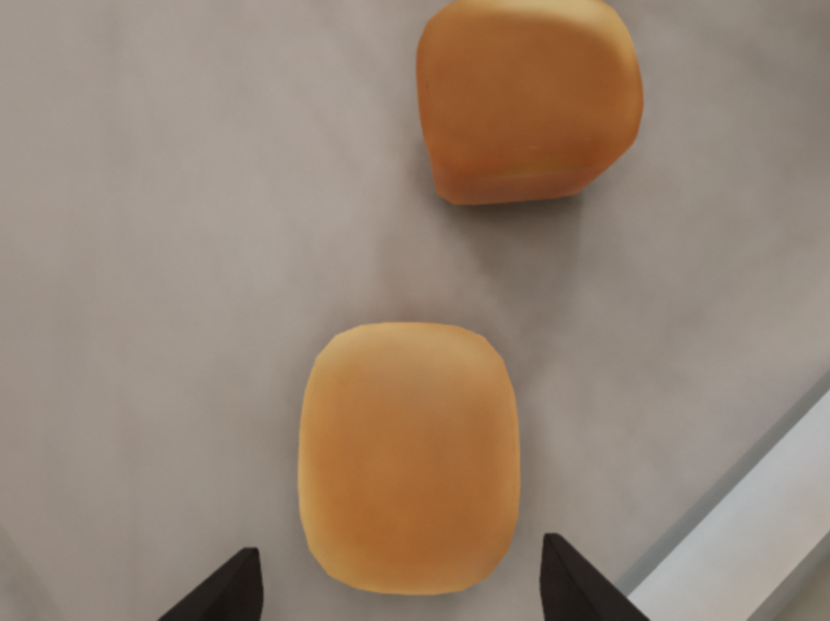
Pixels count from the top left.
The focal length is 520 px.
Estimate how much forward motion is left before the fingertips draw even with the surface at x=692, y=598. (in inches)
Still 0.7 in.
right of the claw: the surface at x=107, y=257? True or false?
False.
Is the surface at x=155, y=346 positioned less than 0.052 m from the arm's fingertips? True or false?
False.
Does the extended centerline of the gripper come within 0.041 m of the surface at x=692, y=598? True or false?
False.
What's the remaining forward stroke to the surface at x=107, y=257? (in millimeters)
75 mm ahead.
